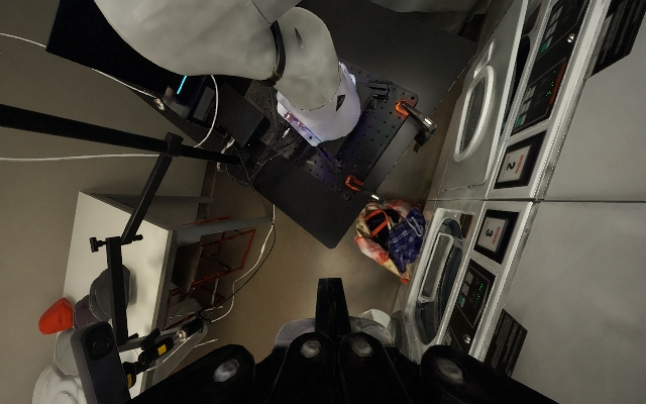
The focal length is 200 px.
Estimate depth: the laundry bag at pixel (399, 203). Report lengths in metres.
1.38 metres.
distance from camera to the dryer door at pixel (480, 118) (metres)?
0.68 metres.
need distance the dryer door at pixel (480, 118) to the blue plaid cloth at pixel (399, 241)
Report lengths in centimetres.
73 centimetres.
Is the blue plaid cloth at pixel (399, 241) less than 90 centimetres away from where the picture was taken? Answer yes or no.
No.
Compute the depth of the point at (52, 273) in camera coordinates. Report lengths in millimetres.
1159 millimetres.
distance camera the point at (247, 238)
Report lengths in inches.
75 inches.
